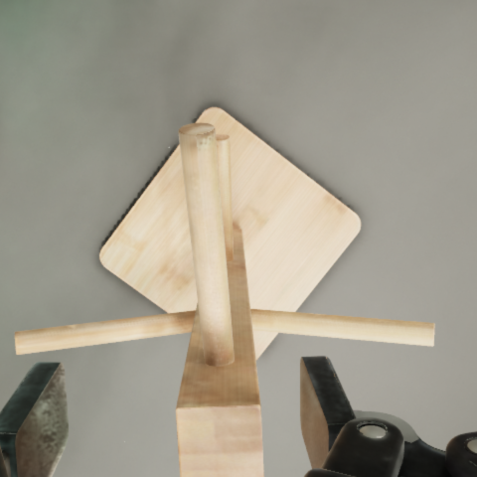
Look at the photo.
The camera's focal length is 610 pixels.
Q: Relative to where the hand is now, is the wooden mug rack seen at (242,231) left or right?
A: right
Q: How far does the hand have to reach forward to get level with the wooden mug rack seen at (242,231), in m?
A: 0.33 metres
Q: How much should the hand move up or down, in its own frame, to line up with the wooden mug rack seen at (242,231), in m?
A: down 0.02 metres
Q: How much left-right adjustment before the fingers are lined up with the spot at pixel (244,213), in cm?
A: right 3 centimetres
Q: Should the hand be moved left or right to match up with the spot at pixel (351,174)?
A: right
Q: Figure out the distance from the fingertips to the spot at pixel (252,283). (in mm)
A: 336 millimetres
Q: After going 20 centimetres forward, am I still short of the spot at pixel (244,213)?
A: yes
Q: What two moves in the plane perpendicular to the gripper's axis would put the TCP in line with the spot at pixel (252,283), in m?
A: right 0.03 metres and down 0.06 metres
